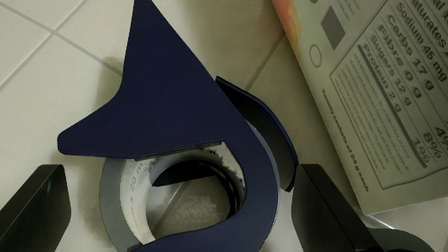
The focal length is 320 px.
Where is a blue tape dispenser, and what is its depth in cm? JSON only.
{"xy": [172, 130], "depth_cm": 9.4}
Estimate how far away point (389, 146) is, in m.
0.112
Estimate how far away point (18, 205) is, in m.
0.079
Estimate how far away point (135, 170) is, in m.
0.108
